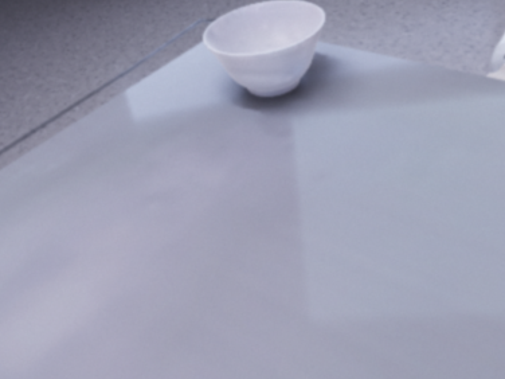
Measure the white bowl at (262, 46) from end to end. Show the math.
Actual size ≈ 11.8 cm
Endpoints: (229, 74), (314, 4)
Apparent size = sqrt((314 - 229)^2 + (74 - 4)^2) = 110 px
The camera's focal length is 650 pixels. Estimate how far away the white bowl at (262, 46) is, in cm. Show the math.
Depth = focal length * actual size / apparent size = 650 * 11.8 / 110 = 69.7 cm
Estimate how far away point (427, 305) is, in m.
0.41
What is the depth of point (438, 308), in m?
0.41
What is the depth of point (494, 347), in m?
0.38
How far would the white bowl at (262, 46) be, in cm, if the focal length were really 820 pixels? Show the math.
Depth = focal length * actual size / apparent size = 820 * 11.8 / 110 = 88.0 cm
